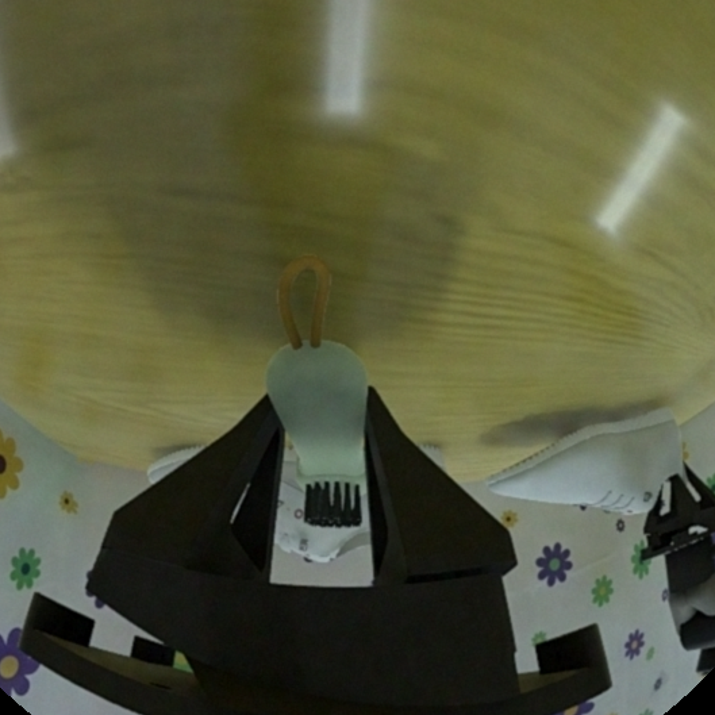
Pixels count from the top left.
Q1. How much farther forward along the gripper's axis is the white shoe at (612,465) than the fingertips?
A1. 2.1 centimetres

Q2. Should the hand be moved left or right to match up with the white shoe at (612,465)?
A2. right

